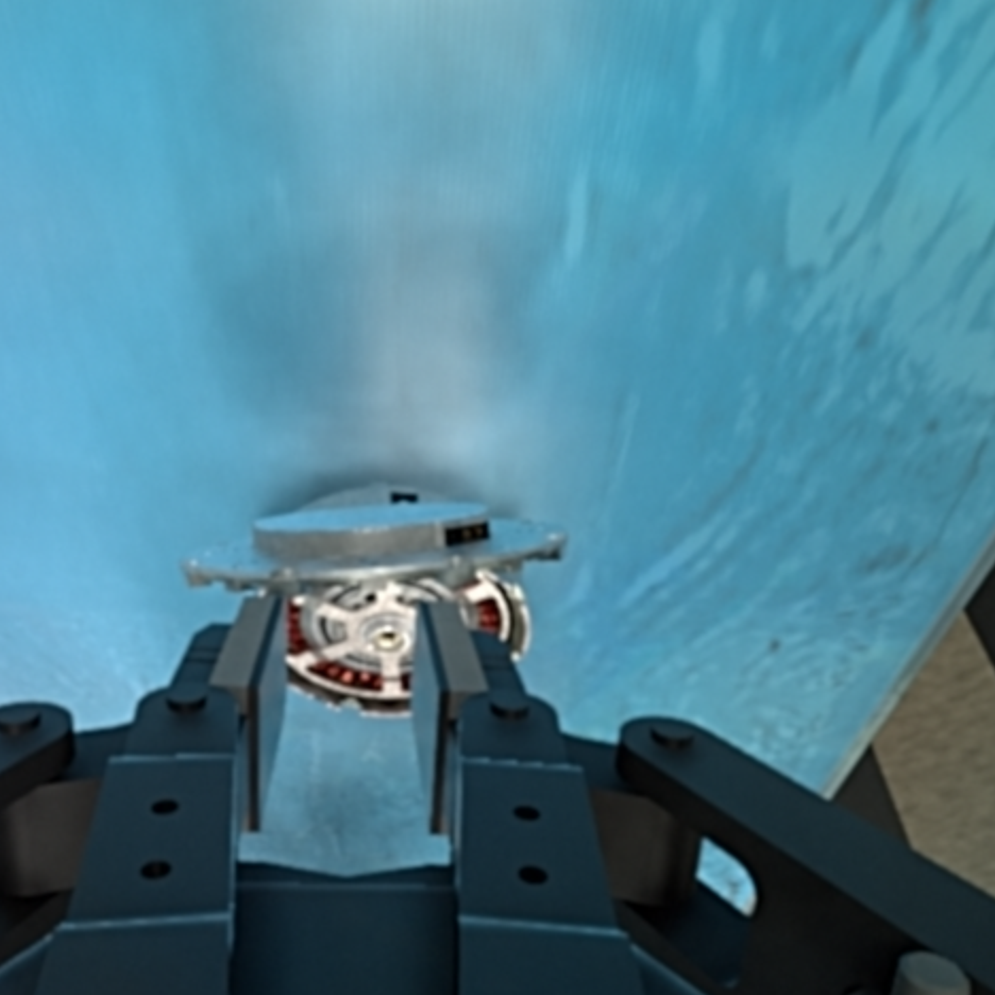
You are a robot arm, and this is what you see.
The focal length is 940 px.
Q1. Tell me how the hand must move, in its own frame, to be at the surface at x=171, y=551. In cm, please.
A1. 6.8 centimetres left / 4.0 centimetres down / 19.0 centimetres forward

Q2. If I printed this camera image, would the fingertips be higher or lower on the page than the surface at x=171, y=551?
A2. lower

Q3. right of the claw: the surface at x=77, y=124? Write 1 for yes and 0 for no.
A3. 0

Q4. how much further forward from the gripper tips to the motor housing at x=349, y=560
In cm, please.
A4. ~5.4 centimetres

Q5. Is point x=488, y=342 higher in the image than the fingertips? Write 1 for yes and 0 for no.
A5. 1

